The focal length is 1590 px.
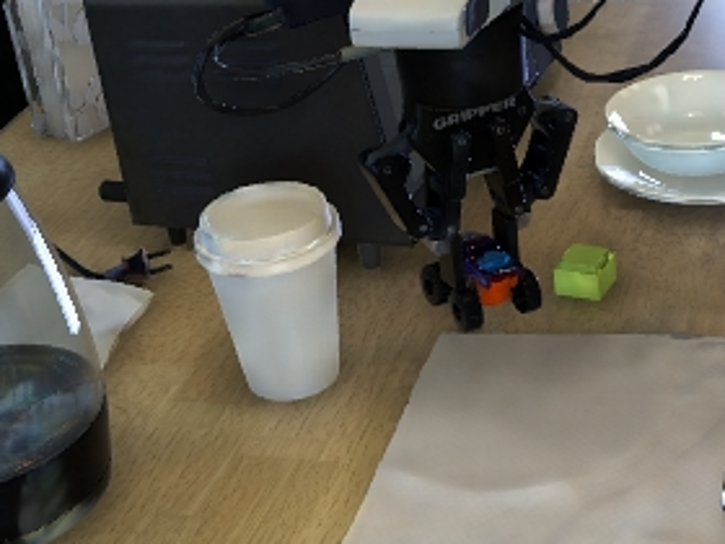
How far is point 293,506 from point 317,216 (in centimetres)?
17.1

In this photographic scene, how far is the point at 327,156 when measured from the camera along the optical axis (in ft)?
3.584

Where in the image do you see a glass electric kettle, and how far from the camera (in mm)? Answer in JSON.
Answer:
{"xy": [3, 405], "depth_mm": 845}

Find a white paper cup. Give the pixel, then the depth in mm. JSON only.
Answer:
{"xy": [291, 363], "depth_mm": 976}

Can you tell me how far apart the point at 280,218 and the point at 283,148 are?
0.538 feet

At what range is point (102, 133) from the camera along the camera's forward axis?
1.419 m

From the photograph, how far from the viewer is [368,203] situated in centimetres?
109.8

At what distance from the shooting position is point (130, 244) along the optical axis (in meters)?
1.215

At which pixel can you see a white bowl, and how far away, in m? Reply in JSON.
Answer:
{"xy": [682, 107], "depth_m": 1.237}

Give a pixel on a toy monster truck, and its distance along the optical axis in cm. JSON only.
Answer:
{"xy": [477, 252], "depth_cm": 97.1}

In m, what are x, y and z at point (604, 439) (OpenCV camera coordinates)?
(0.137, 0.095, 0.909)

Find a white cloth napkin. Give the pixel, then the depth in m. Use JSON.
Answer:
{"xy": [591, 537], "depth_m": 0.834}

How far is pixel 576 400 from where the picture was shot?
947 mm

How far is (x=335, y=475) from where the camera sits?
0.920 metres

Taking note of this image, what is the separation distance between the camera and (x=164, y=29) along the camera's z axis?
1.094 meters

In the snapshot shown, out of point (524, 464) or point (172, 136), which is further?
point (172, 136)

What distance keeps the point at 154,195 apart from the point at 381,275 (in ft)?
0.609

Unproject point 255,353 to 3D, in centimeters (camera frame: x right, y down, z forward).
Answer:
(-6.6, 5.0, 97.6)

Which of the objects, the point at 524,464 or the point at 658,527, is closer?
the point at 658,527

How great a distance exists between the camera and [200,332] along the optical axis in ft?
3.555

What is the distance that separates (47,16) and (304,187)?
0.470 metres
